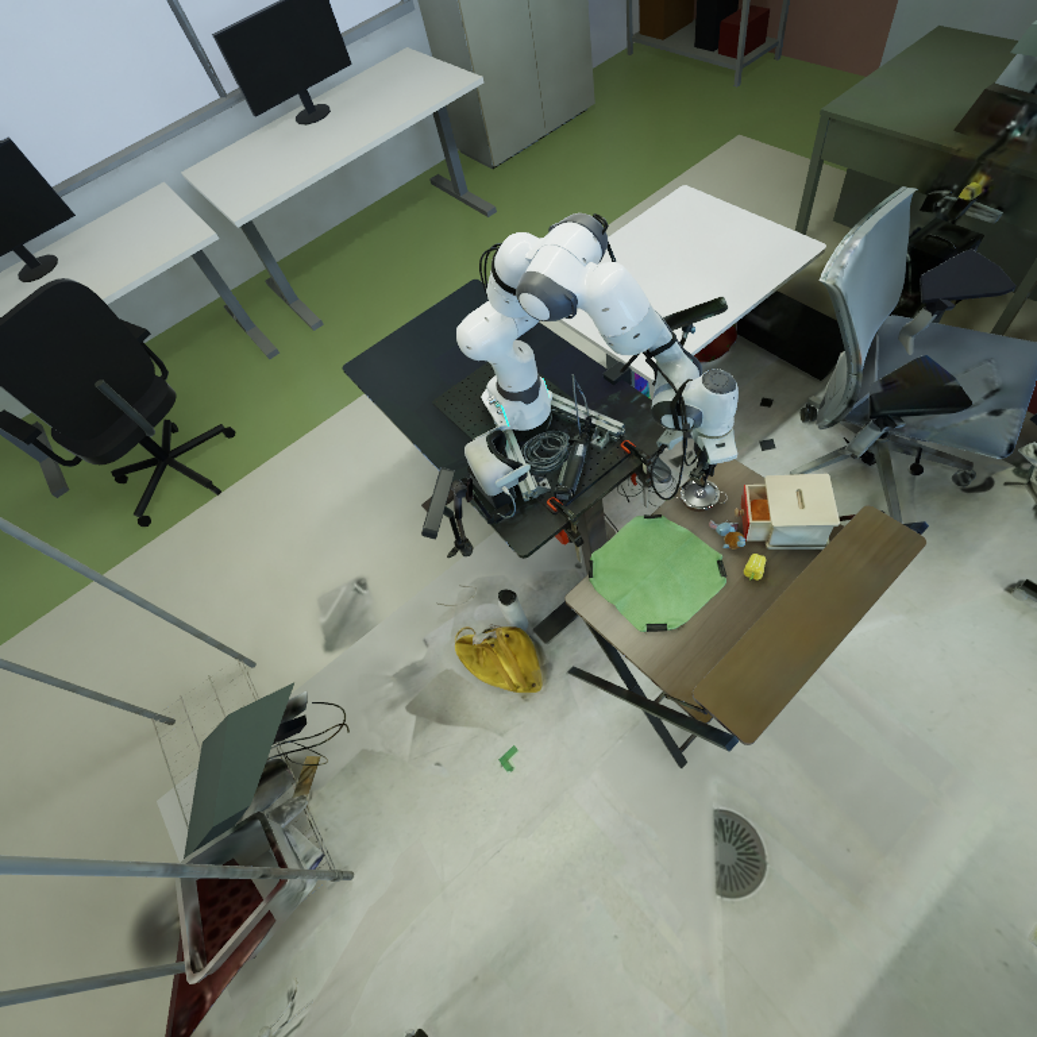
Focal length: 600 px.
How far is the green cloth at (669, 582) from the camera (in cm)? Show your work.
Actual size ≈ 29.6 cm
Endpoints: (618, 532), (698, 611)
Size in the image = √((698 - 618)² + (611 - 532)²) = 112 px
Depth = focal length · actual size / size in the image = 600 · 29.6 / 112 = 158.6 cm
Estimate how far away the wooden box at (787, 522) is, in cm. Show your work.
Actual size ≈ 18.6 cm
Endpoints: (787, 475), (787, 549)
Size in the image = 549 - 475 = 74 px
Depth = focal length · actual size / size in the image = 600 · 18.6 / 74 = 150.8 cm
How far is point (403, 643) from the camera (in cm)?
233.8
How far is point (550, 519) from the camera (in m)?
1.599
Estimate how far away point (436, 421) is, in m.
1.863
